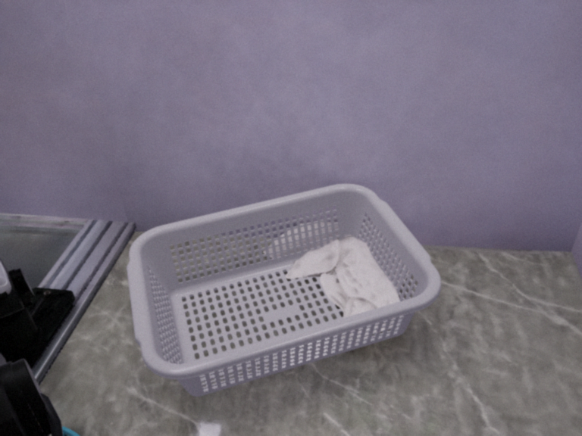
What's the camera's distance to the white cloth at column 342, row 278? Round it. About 30 inches.
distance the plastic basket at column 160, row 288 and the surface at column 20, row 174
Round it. About 15 inches.
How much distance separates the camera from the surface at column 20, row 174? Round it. About 37 inches.
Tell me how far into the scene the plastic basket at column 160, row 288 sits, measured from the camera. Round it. About 30 inches.
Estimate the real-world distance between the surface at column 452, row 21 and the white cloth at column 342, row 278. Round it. About 14 inches.
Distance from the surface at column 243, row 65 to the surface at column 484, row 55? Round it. About 12 inches.
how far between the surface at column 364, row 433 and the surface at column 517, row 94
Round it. About 18 inches.
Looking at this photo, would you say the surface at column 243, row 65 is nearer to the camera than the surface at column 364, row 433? No.
